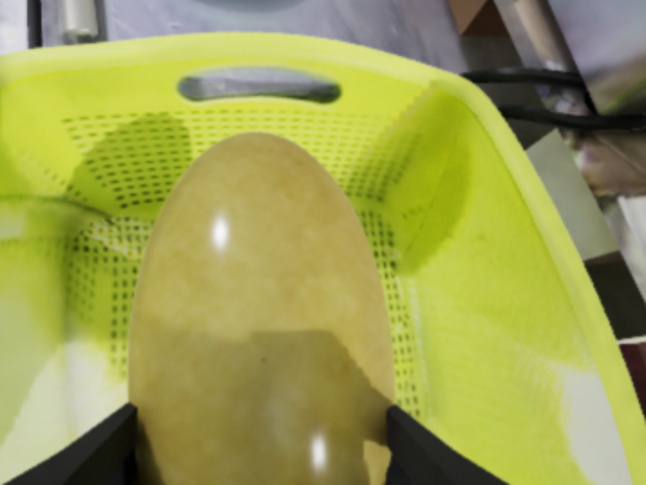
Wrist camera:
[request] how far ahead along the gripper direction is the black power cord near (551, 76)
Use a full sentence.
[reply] Counting only the direction the gripper points, the black power cord near (551, 76) is ahead of the jaw tips by 136 mm.
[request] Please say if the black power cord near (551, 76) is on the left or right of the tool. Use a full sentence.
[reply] For alignment with the black power cord near (551, 76), the direction of travel is right.
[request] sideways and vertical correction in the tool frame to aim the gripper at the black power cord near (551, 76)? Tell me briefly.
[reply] You'd move 158 mm right and 101 mm up.
